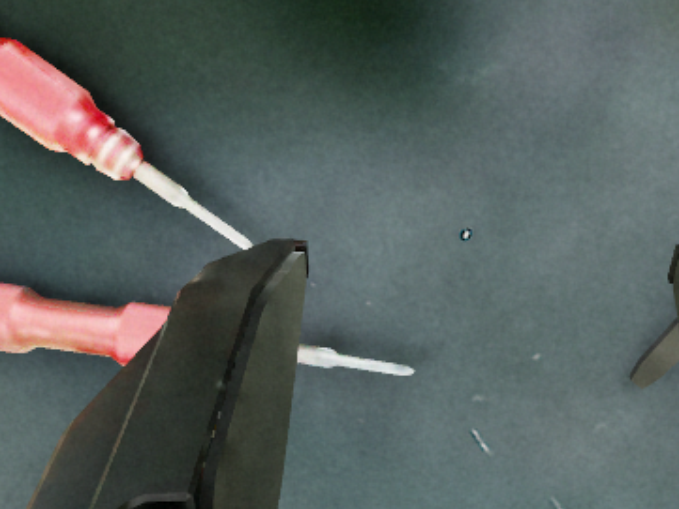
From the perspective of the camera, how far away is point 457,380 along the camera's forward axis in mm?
159

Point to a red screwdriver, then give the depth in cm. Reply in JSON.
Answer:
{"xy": [25, 76], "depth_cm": 14.8}

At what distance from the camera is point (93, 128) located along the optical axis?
15.0cm

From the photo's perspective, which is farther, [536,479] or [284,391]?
[536,479]

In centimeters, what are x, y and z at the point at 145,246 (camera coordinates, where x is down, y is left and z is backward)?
(-0.1, 3.8, -16.3)

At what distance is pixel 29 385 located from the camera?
17.6cm

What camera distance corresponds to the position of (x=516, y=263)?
0.15 metres

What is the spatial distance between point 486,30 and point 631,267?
0.05 meters

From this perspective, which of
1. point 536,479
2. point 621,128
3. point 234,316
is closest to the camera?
point 234,316

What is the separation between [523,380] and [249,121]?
0.238 feet

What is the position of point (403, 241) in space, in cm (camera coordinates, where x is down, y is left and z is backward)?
(-0.2, -1.2, -15.4)

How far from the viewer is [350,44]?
0.15 meters

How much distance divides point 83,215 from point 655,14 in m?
0.11

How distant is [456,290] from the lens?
0.15 metres

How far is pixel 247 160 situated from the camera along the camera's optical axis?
15.5 cm

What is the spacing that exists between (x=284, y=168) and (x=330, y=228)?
0.01 meters

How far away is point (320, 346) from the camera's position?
0.16 meters

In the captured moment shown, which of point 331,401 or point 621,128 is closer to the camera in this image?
point 621,128
